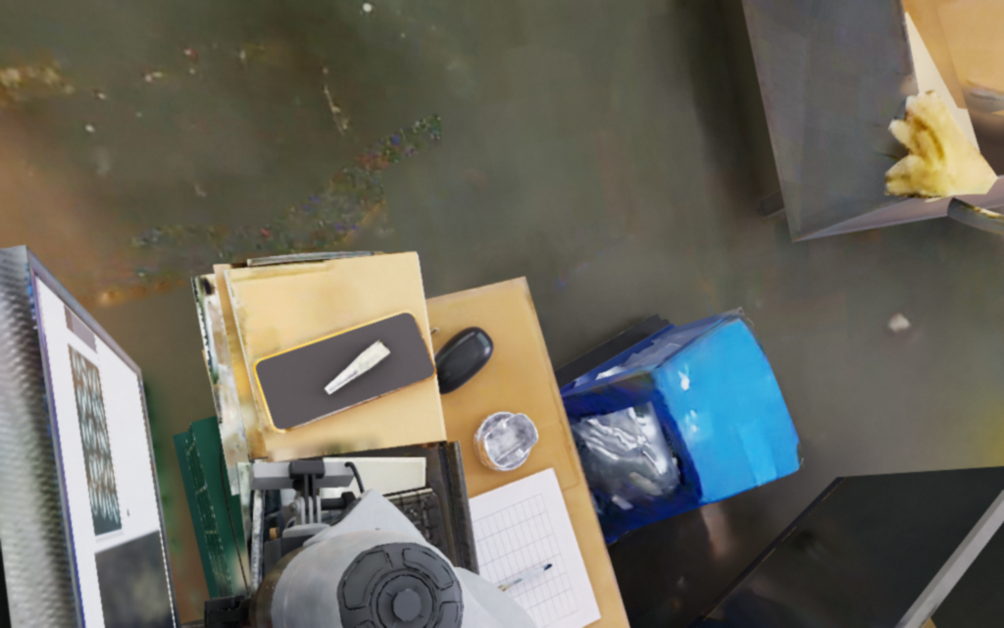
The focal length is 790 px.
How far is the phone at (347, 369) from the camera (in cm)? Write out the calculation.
Real size ≈ 17.9 cm
Endpoints: (261, 399), (426, 343)
Size in pixels = √((426 - 261)² + (399 - 343)²) = 174 px
Depth = focal length · real size / size in pixels = 790 · 17.9 / 174 = 81.3 cm
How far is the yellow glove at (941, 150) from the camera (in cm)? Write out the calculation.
Real size ≈ 18.3 cm
Endpoints: (941, 100), (941, 197)
Size in pixels = 197 - 100 = 97 px
Depth = focal length · real size / size in pixels = 790 · 18.3 / 97 = 149.0 cm
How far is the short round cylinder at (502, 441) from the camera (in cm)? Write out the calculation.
Real size ≈ 8.5 cm
Endpoints: (473, 441), (537, 441)
Size in pixels = 537 - 473 = 64 px
Depth = focal length · real size / size in pixels = 790 · 8.5 / 64 = 104.9 cm
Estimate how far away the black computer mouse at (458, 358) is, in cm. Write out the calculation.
Real size ≈ 5.9 cm
Endpoints: (444, 344), (475, 375)
Size in pixels = √((475 - 444)² + (375 - 344)²) = 44 px
Depth = focal length · real size / size in pixels = 790 · 5.9 / 44 = 105.9 cm
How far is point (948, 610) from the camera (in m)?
1.80
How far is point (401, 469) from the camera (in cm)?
82.7
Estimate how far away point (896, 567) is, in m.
1.41
